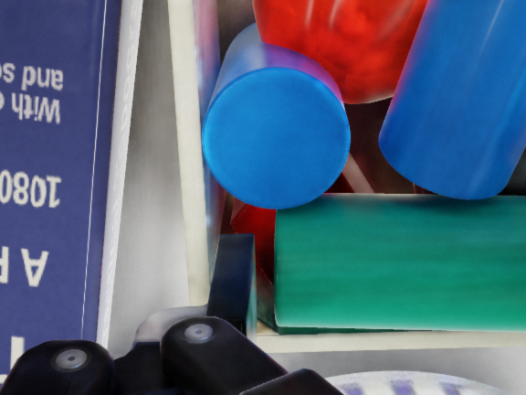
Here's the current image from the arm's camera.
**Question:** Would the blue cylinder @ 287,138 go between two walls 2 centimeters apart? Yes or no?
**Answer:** No.

